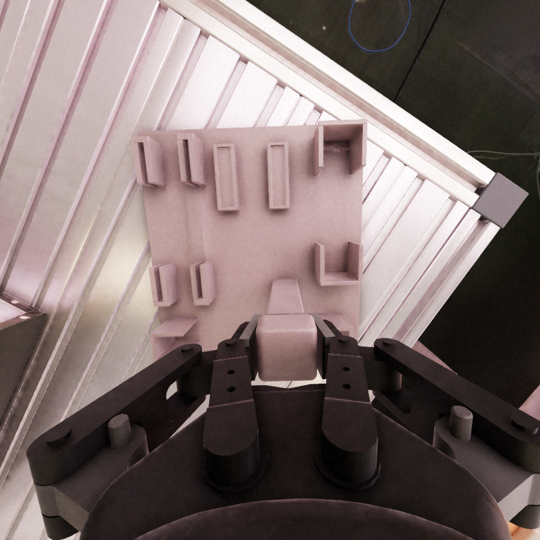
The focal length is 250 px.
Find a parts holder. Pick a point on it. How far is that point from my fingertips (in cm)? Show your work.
Where the fingertips would meet: pixel (286, 332), depth ≈ 15.2 cm
Parts holder: pixel (290, 246), depth ≈ 24.6 cm
Ahead = object depth − fingertip depth = 24.6 − 15.2 = 9.4 cm
Right of the fingertips ≈ 0.6 cm
Down from the fingertips ≈ -6.1 cm
Straight-line distance = √(ahead² + right² + down²) = √(9.4² + 0.6² + (-6.1)²) = 11.2 cm
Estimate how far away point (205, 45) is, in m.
0.224
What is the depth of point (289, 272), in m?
0.251
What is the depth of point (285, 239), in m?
0.245
